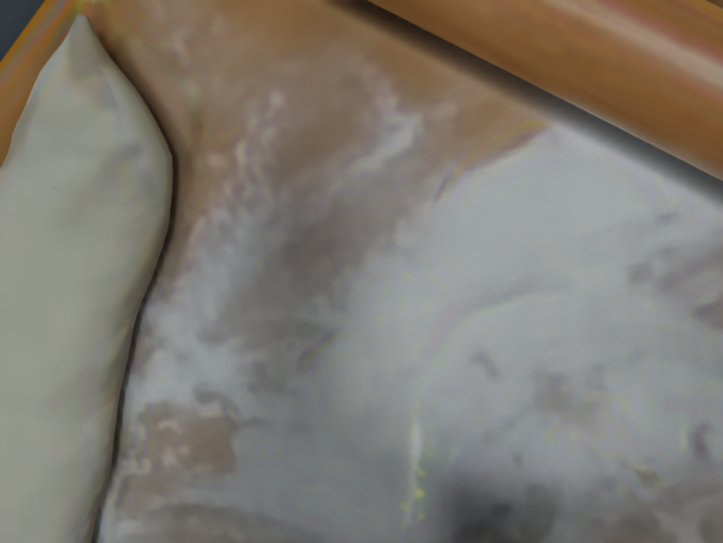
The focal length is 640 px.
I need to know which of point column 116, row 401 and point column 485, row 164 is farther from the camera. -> point column 116, row 401
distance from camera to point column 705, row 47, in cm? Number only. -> 10.8
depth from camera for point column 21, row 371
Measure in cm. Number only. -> 16.1
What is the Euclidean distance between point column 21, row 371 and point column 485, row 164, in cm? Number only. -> 12.4
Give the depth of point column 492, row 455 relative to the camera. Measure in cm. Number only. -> 16.0
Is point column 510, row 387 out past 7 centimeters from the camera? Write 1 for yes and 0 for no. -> 1
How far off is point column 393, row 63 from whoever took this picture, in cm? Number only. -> 14.5
